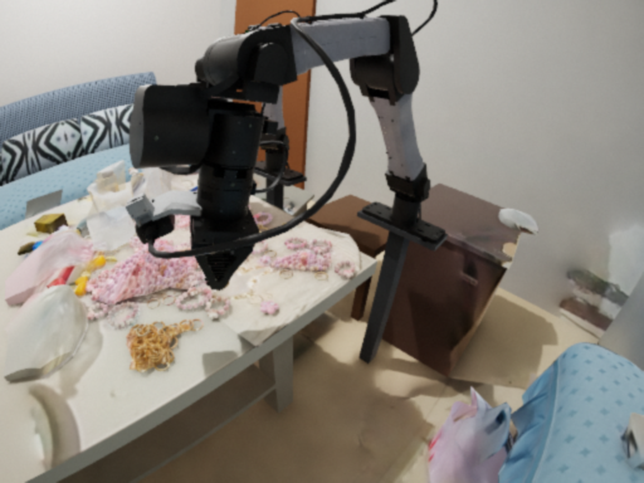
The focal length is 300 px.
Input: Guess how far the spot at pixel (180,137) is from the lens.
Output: 21.0 centimetres
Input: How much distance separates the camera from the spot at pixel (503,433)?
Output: 47.5 centimetres
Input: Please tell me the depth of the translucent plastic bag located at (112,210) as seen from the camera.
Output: 56.9 centimetres
